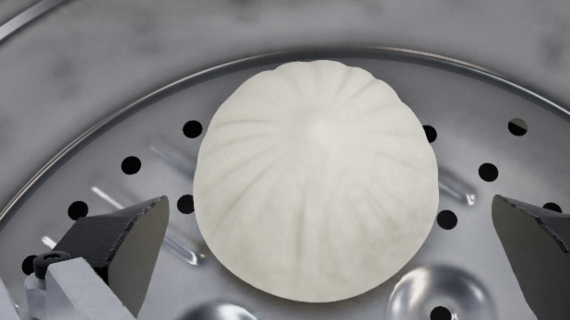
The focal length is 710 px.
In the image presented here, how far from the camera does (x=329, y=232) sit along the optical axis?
7.70 inches

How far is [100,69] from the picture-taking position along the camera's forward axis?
22.9cm

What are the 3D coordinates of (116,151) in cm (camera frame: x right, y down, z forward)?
(-5.8, -0.3, 24.9)

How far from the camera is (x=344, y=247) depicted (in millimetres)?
197

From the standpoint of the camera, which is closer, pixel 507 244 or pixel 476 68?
pixel 507 244

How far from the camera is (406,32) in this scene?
0.249 meters

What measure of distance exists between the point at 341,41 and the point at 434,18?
0.118ft

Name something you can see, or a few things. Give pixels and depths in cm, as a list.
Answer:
- white steamed baozi [315,143]: 19.0 cm

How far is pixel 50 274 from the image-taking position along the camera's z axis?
0.113 m

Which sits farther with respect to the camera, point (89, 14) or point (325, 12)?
point (325, 12)

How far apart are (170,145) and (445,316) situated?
12.8cm

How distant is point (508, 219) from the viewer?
0.570ft

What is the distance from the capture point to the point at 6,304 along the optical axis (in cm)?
10.1

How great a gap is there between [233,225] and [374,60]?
0.091 meters

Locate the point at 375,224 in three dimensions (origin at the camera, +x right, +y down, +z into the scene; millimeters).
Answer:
(25, 18, 198)

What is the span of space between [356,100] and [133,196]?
0.086 m

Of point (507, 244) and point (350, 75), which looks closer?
point (507, 244)

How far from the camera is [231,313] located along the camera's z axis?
22.8cm
